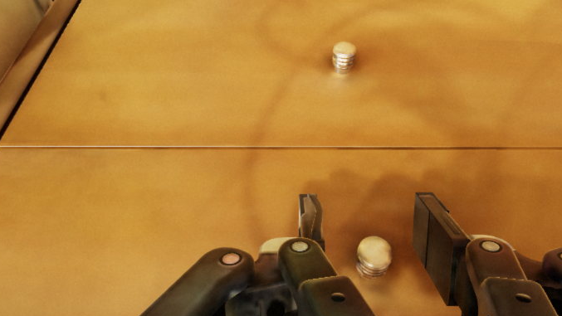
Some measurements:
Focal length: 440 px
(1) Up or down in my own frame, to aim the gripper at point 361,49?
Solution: Up
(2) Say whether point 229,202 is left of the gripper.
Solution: Yes
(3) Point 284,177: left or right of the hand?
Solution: Left
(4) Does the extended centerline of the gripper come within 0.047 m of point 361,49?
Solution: No
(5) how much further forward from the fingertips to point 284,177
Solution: 0.040 m
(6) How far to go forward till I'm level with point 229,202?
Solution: 0.029 m
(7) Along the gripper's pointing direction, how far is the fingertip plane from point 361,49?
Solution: 0.122 m
